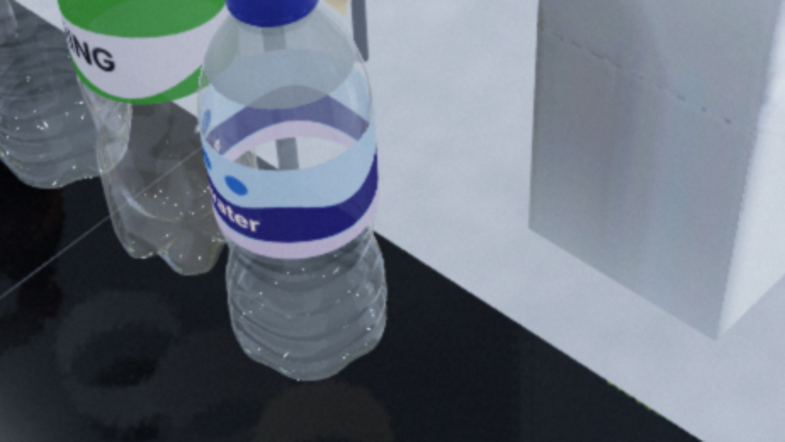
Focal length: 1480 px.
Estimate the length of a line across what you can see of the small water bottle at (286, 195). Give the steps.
Physical size ≈ 6.0 cm
Endpoints: (212, 205), (378, 183)
Apparent size = √((378 - 212)² + (205 - 183)²) = 167 px
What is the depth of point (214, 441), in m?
0.565
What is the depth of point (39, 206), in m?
0.663
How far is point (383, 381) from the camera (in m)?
0.576
